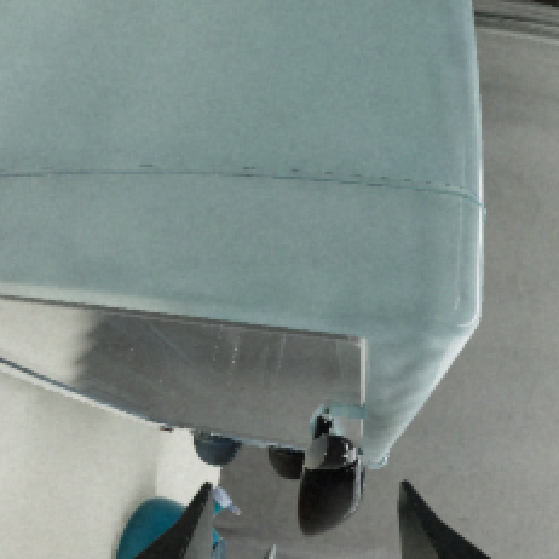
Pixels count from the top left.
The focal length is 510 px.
| pixel 320,202 distance to camera (meters) | 0.064 |
| pixel 294,499 observed depth (meters) | 1.063 |
| straight-line distance the light blue toaster oven at 255,110 to pixel 39,521 (meters) | 0.304 |
| the light blue toaster oven at 255,110 depth (meters) | 0.072 |
